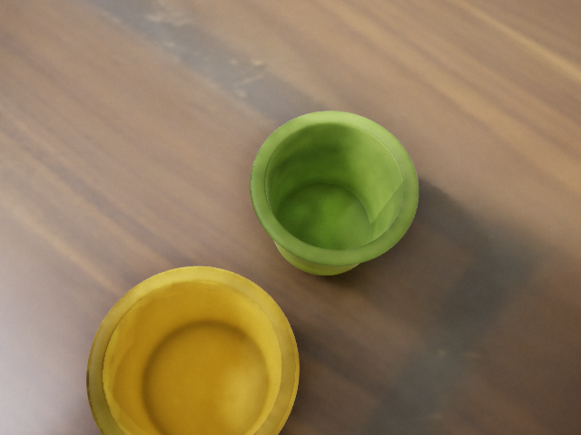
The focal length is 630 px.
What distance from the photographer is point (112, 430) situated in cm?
15.9

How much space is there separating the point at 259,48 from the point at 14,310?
0.432 feet

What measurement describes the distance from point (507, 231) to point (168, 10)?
0.156 metres

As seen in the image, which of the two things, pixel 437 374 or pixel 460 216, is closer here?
pixel 437 374

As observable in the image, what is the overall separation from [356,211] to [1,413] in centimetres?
13.2

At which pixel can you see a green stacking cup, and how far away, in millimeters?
[339, 186], 227 millimeters

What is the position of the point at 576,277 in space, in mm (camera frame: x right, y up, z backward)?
(100, -21, -220)

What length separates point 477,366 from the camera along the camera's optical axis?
0.208 m

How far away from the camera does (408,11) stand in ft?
0.847

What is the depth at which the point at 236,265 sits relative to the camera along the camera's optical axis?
21.7 cm

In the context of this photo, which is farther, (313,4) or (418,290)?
(313,4)

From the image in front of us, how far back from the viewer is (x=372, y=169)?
208 millimetres

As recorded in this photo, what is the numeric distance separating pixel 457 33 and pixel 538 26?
0.034 m

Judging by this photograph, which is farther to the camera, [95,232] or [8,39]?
[8,39]

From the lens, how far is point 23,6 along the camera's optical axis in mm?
251

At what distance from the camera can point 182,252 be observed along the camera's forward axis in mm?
218

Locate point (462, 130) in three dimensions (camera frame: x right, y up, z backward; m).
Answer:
(0.065, 0.033, -0.239)

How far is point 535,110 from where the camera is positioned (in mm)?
244
